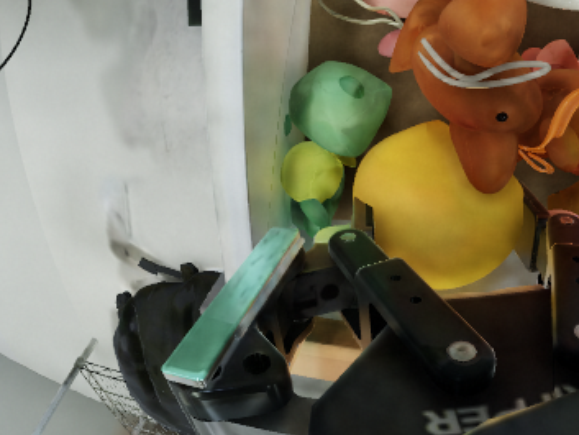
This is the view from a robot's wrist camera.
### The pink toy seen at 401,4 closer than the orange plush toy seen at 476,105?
nope

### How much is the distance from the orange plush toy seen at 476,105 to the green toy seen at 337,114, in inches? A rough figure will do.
2 inches

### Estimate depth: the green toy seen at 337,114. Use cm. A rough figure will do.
Depth: 14 centimeters.

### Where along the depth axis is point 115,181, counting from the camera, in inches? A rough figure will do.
Roughly 36 inches from the viewpoint.

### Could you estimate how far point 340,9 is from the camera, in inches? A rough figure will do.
Somewhere near 6 inches.

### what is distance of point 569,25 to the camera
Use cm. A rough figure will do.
The camera is 14 centimeters from point 569,25.

